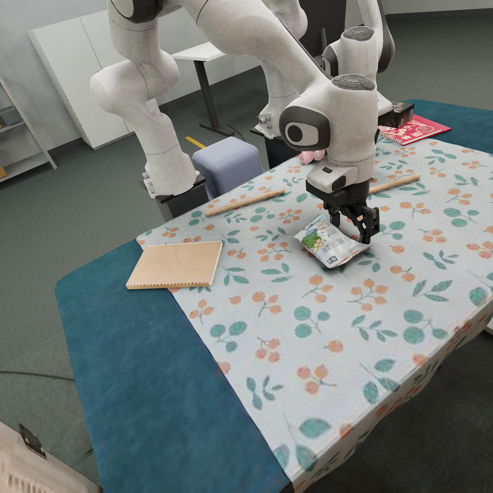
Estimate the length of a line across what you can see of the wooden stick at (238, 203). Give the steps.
Actual size ≈ 23.6 cm
Edge pixels: (205, 214), (284, 190)
Apparent size = √((284 - 205)² + (214 - 190)²) = 83 px
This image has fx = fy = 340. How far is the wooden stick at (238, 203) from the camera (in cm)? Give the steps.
Distance = focal length · actual size / apparent size = 340 · 23.6 / 83 = 96.7 cm
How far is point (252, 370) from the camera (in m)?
0.58
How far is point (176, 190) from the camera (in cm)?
109.2
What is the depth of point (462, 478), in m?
1.00
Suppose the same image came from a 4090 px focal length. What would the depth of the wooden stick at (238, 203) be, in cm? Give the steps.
Distance = focal length · actual size / apparent size = 4090 · 23.6 / 83 = 1162.9 cm
